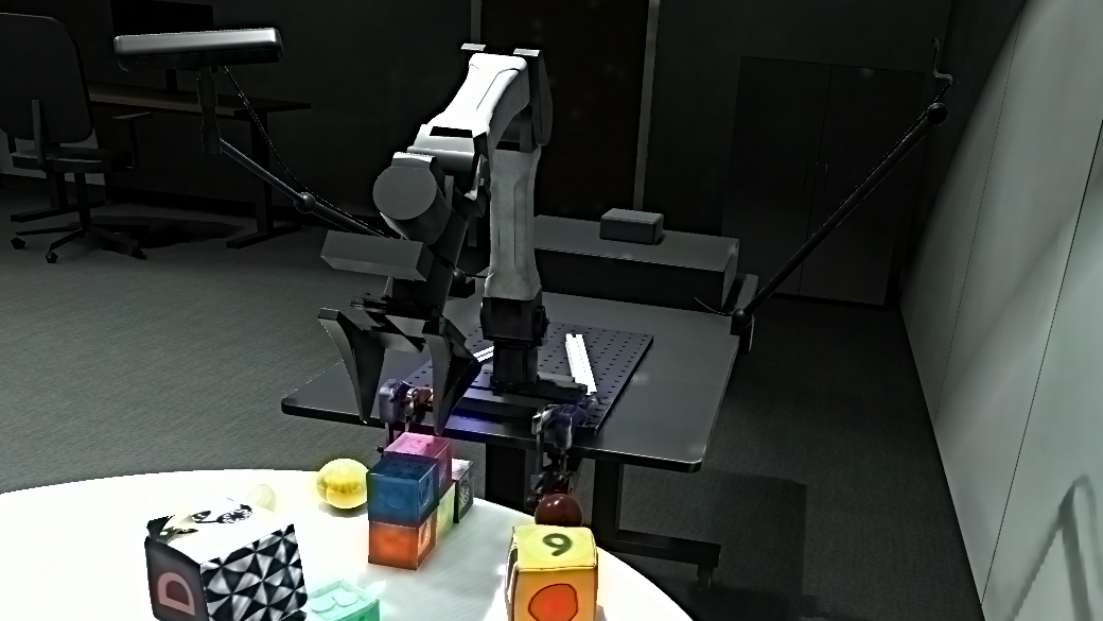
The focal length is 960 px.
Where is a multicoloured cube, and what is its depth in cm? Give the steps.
Location: (564, 581)
Edges: (504, 581), (598, 586)
Size in the image = sqrt((598 - 504)**2 + (586 - 581)**2) = 94 px
True size ~ 8.8 cm
Depth = focal length * true size / size in the image = 960 * 8.8 / 94 = 89.9 cm
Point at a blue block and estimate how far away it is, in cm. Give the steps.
Location: (407, 477)
Edges: (403, 453), (403, 526)
Size in the image = 526 - 453 = 73 px
True size ~ 7.8 cm
Depth = focal length * true size / size in the image = 960 * 7.8 / 73 = 102.6 cm
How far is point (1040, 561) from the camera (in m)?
1.969
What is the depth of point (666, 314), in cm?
190.5
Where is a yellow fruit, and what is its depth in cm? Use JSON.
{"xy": [338, 489], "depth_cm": 106.6}
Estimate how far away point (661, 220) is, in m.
2.121
